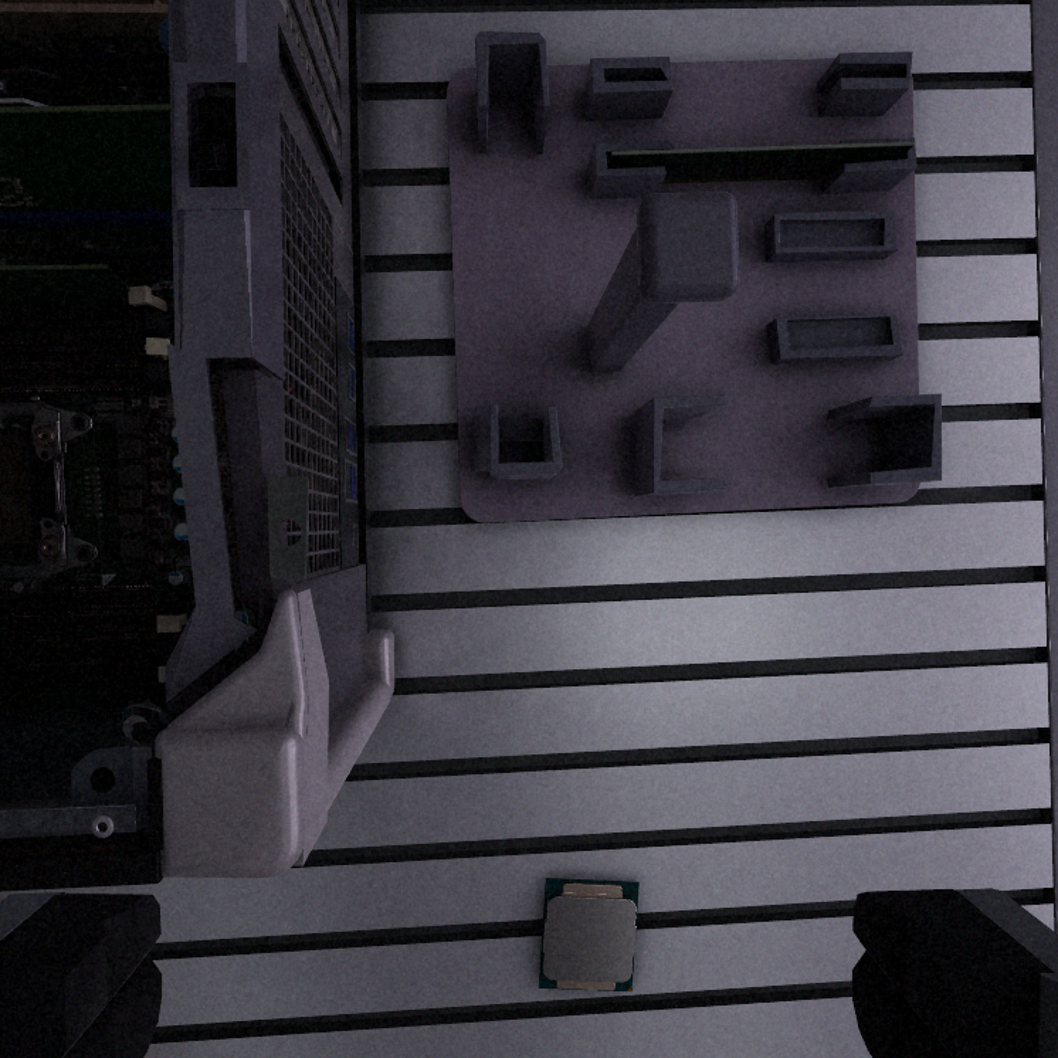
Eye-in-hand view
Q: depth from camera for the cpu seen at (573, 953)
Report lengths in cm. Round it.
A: About 35 centimeters from the camera.
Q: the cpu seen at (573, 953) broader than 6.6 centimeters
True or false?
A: False.
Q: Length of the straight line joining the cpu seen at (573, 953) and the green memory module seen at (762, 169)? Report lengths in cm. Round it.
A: Approximately 38 centimeters.
